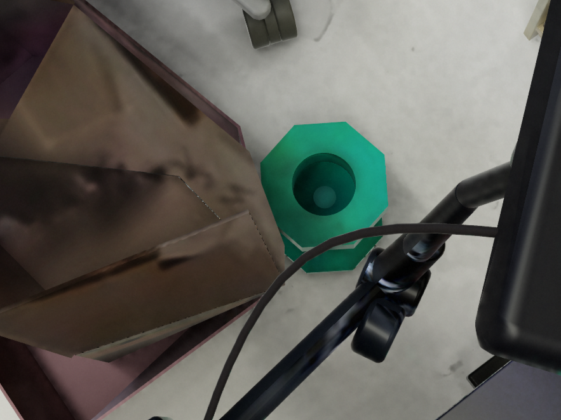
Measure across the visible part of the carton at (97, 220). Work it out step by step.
Physical size ≈ 22.2 cm
Opposite edges: (17, 103), (175, 333)
Size in the image = √((175 − 17)² + (333 − 103)²) = 279 px
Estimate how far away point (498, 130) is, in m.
1.563
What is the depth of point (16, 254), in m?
1.036
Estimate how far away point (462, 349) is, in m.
1.531
